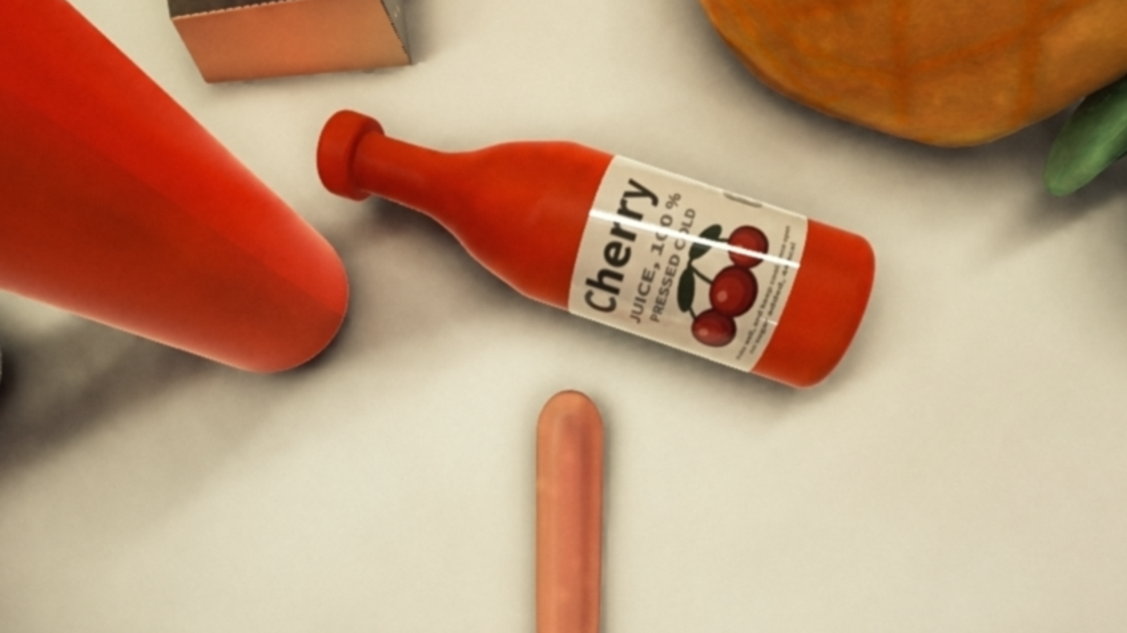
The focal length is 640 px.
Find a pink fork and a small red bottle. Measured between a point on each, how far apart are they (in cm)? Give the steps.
Pink fork: pixel (562, 499), depth ≈ 13.3 cm
Small red bottle: pixel (555, 213), depth ≈ 11.5 cm
Offset across the image ≈ 5.4 cm
Depth offset = 13.3 − 11.5 = 1.8 cm
Distance = √(offset across the image² + depth offset²) = √(5.4² + 1.8²) = 5.7 cm
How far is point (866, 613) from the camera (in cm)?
13.7
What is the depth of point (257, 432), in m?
0.141
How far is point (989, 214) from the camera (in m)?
0.149
